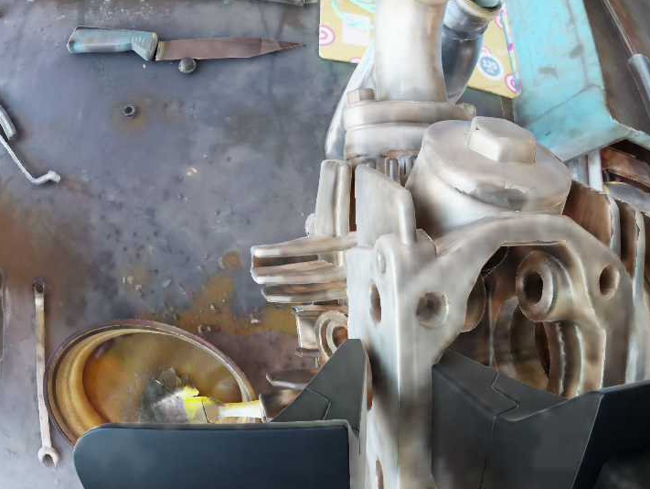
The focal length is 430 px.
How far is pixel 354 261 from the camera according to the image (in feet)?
0.37

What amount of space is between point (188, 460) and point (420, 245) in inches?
2.39

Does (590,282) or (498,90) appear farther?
(498,90)

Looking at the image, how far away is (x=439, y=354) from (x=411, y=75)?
9.8 centimetres

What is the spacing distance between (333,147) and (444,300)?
29.2cm

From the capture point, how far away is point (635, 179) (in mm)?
431

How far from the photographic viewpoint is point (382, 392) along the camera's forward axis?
3.72 inches

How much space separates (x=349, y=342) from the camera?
0.10 metres

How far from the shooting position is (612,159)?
16.28 inches

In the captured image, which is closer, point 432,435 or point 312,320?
point 432,435

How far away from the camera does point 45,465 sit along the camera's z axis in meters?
0.30

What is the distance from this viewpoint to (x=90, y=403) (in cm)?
31.4

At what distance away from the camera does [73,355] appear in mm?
289

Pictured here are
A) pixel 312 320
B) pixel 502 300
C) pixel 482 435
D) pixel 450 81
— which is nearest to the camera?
pixel 482 435

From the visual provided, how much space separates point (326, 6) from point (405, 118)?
1.168 feet

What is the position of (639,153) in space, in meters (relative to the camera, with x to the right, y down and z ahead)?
(0.409, -0.131, 0.457)

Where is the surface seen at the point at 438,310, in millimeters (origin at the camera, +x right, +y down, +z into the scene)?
(24, 14, 87)
